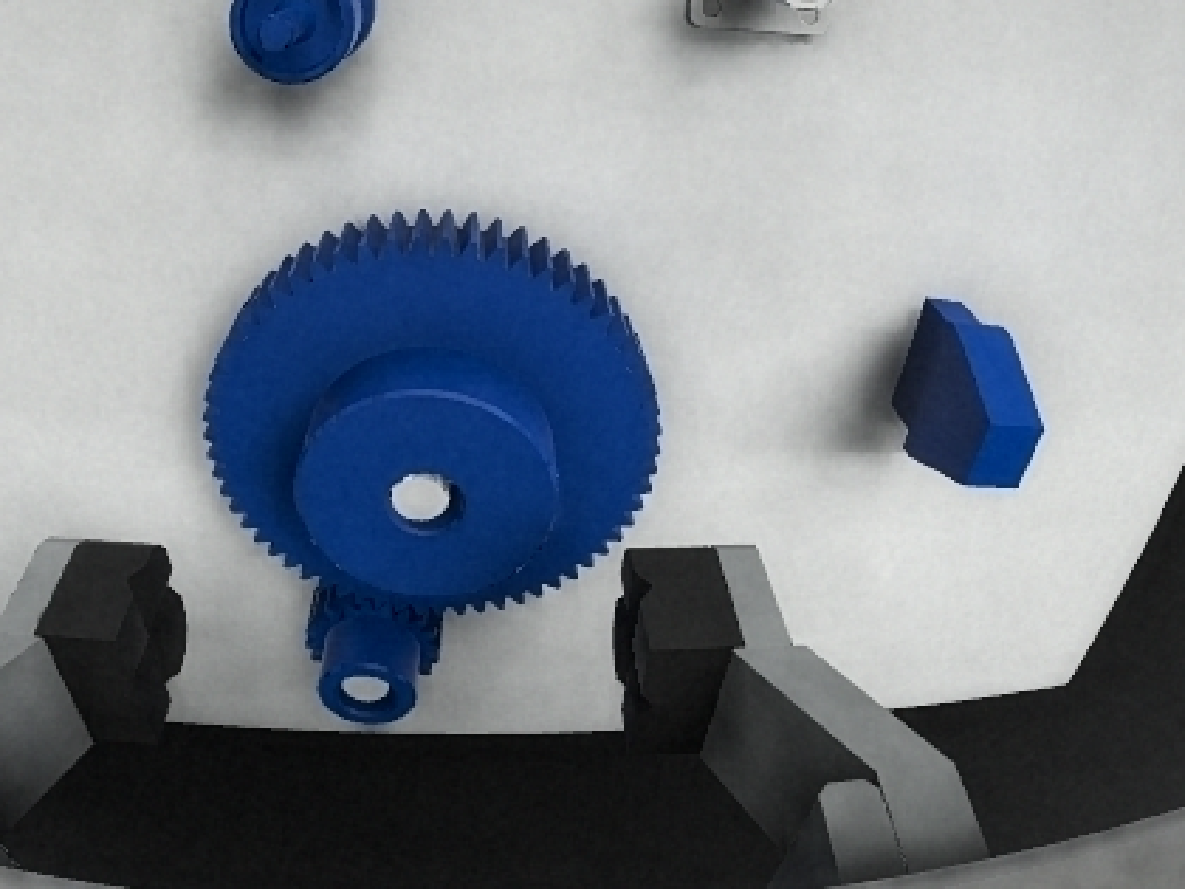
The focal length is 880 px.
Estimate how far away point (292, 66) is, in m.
0.087
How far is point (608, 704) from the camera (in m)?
0.164
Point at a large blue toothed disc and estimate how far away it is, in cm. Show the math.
Pixel: (475, 331)
Endpoints: (209, 440), (654, 385)
Size in pixels = √((654 − 209)² + (440 − 385)²) = 448 px
Actual size ≈ 6.0 cm
Depth = focal length × actual size ÷ size in pixels = 880 × 6.0 ÷ 448 = 11.8 cm
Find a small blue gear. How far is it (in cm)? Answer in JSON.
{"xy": [399, 639], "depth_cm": 13.3}
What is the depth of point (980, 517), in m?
0.138
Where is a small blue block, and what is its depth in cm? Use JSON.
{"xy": [980, 379], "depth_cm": 9.9}
